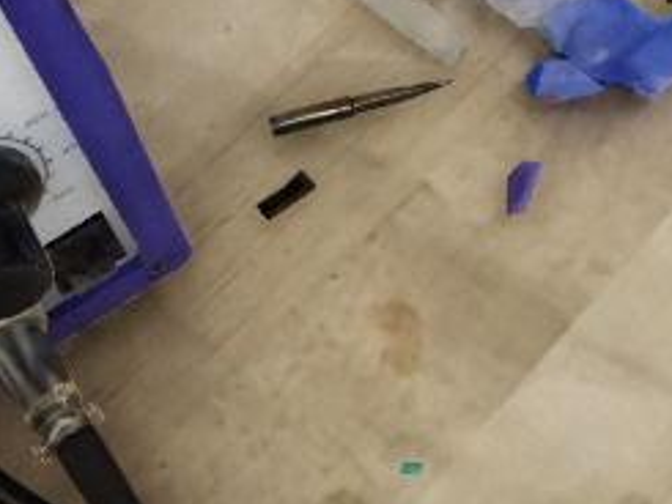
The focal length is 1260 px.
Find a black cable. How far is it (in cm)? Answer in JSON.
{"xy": [12, 488], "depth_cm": 23.1}
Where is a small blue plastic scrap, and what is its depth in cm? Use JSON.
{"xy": [577, 1], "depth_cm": 29.4}
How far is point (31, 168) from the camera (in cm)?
21.6
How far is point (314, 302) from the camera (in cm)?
27.0
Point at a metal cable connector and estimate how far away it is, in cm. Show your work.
Pixel: (39, 379)
Edges: (33, 446), (93, 402)
Size in the image = sqrt((93 - 33)^2 + (446 - 402)^2) = 74 px
Real size: about 1.3 cm
Depth = focal length * real size / size in the image = 1260 * 1.3 / 74 = 22.1 cm
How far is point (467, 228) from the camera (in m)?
0.276
